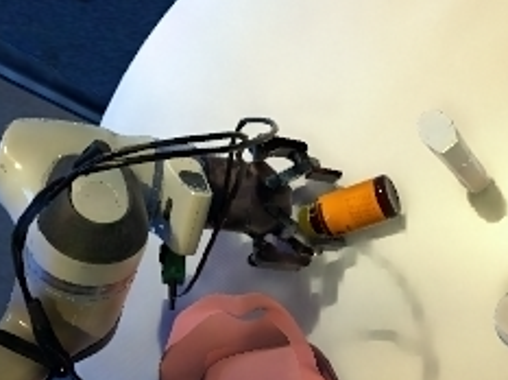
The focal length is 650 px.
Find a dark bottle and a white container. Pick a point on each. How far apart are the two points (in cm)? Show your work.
Dark bottle: pixel (356, 212), depth ≈ 69.1 cm
White container: pixel (472, 173), depth ≈ 63.7 cm
Offset in the image plane ≈ 11.5 cm
Depth offset = 69.1 − 63.7 = 5.4 cm
Distance = √(offset in the image plane² + depth offset²) = √(11.5² + 5.4²) = 12.7 cm
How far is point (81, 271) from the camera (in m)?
0.51
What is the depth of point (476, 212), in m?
0.68
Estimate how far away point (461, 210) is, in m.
0.68
